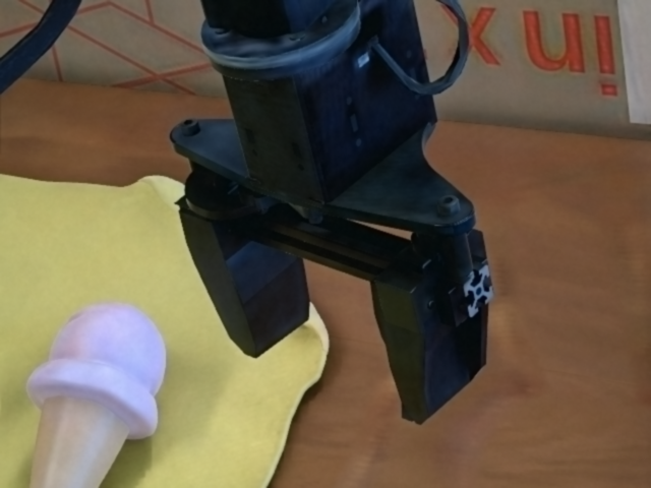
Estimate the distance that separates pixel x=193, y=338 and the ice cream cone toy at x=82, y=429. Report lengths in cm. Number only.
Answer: 6.7
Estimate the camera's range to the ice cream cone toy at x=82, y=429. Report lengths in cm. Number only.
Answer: 60.9
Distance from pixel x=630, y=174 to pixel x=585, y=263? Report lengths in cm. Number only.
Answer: 4.3
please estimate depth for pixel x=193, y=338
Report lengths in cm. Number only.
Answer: 66.4
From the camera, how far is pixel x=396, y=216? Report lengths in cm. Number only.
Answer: 49.4
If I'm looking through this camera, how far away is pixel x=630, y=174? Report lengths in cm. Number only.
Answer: 67.2
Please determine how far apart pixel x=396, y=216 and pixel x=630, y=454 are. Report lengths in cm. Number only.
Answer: 13.5
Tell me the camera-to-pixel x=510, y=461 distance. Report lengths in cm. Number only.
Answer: 59.6
